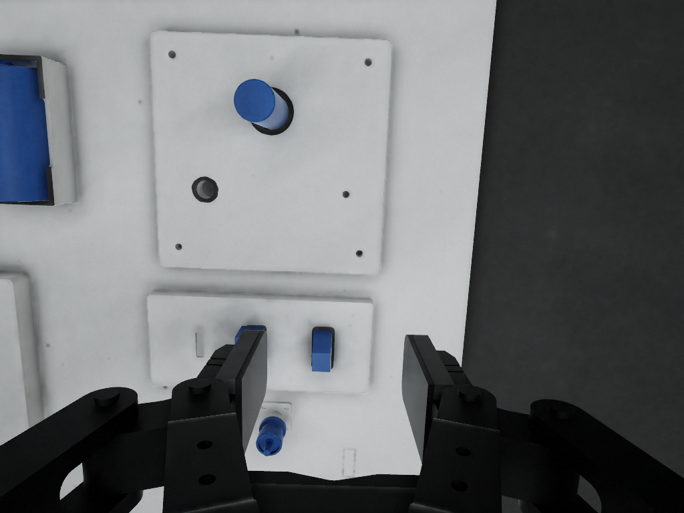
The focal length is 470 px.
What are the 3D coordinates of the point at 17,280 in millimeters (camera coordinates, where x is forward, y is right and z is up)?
(240, -164, -12)

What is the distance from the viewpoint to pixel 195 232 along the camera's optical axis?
0.236m

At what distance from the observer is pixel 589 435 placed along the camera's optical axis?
0.309 ft

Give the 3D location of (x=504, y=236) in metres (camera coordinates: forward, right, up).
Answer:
(0.250, 0.086, 0.011)

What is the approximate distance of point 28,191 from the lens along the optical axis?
213mm

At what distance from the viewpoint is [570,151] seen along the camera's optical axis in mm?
241

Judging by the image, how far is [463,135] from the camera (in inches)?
9.21

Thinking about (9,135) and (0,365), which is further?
(0,365)

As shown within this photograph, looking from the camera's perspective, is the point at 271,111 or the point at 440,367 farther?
the point at 271,111

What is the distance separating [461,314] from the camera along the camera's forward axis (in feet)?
0.831

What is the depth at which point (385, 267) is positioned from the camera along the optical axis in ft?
0.814

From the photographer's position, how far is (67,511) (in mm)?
96

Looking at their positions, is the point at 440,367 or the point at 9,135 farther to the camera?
the point at 9,135

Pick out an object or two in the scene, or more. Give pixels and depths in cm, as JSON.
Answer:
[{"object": "blue stepped cylinder", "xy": [267, 441], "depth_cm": 24.0}, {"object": "blue peg", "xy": [268, 112], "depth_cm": 18.3}, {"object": "blue block", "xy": [320, 363], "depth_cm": 23.2}]

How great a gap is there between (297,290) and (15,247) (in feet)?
0.485

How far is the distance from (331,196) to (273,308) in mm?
65

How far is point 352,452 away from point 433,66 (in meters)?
0.211
